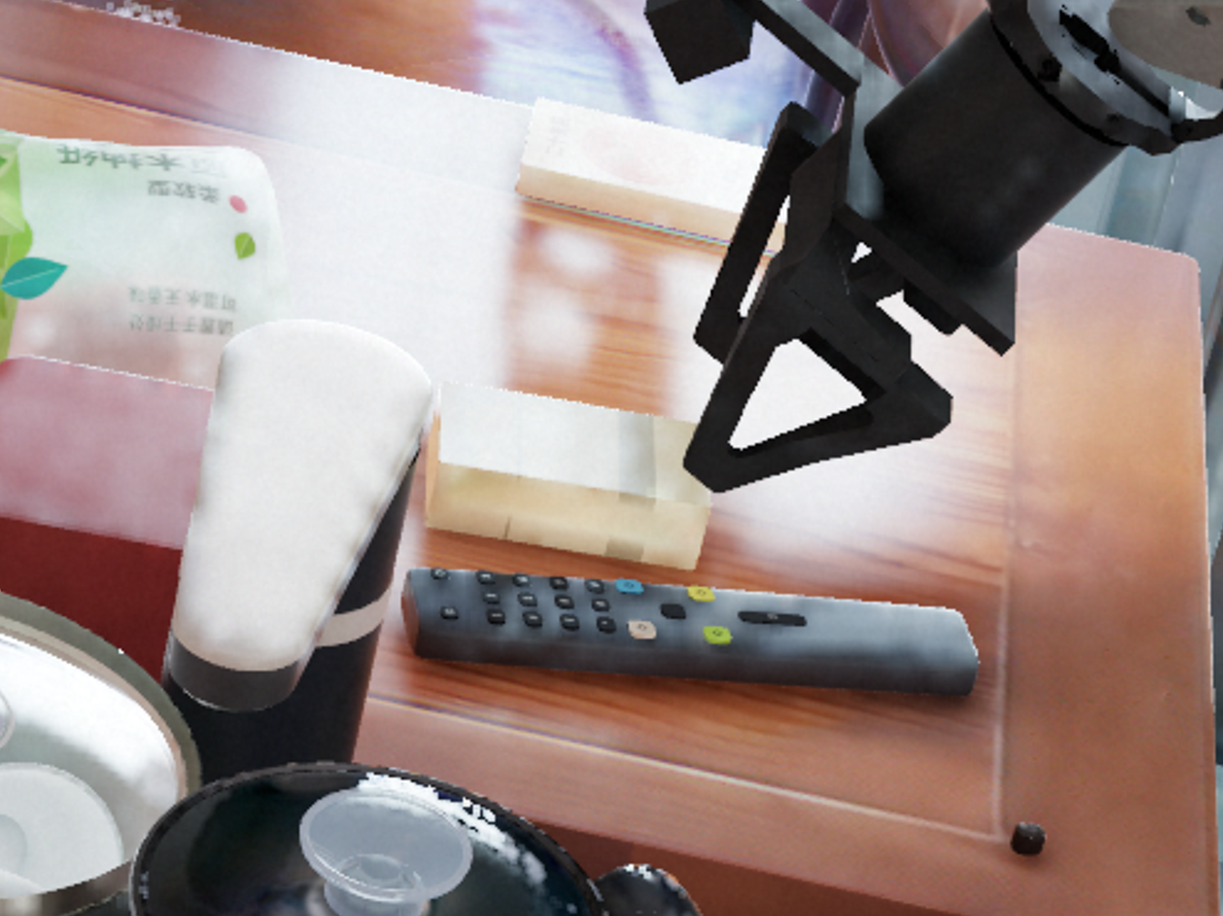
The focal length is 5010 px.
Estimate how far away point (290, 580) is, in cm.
123.3
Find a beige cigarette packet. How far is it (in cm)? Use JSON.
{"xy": [630, 479], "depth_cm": 158.7}
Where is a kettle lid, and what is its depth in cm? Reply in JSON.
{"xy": [367, 885], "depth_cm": 117.7}
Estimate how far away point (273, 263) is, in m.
1.592
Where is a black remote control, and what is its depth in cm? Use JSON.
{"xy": [486, 632], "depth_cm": 151.3}
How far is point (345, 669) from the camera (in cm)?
134.8
